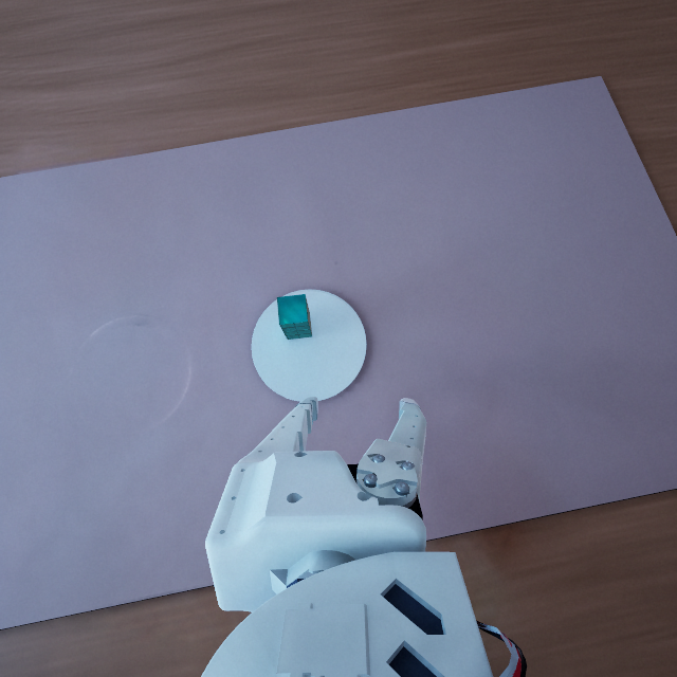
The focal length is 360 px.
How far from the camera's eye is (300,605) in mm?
86

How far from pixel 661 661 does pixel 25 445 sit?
455mm

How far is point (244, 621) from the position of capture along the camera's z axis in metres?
0.085

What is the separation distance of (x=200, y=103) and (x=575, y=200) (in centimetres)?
35.6

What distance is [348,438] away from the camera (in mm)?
267

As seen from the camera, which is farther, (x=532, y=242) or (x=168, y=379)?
(x=532, y=242)

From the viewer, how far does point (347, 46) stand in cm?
36.6

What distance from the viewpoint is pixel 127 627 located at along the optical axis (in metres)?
0.239

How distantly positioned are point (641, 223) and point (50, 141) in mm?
534

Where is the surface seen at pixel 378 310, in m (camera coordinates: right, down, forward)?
(0.032, -0.023, 0.293)

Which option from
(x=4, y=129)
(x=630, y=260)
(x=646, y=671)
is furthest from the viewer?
(x=4, y=129)

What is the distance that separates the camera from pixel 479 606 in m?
0.242

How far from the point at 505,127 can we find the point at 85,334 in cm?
40.7

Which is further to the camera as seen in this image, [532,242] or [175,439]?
[532,242]

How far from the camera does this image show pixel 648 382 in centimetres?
27.8

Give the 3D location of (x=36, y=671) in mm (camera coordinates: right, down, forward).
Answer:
(-193, 212, 233)

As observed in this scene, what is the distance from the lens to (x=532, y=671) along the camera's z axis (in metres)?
0.233
